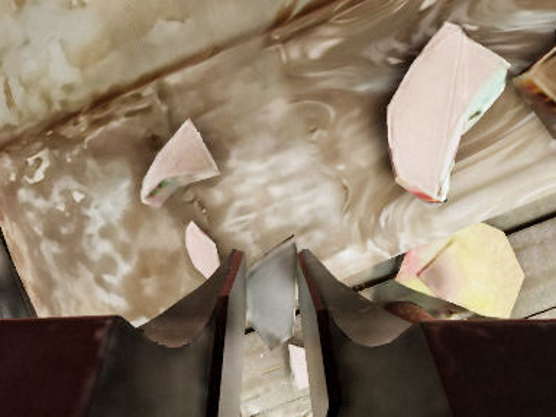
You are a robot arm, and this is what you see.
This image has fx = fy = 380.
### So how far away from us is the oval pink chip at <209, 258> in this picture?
6.9 inches

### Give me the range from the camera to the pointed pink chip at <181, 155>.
6.6 inches

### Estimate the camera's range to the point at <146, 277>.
7.1 inches

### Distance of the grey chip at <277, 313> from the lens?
5.8 inches

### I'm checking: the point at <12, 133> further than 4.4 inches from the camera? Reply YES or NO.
YES

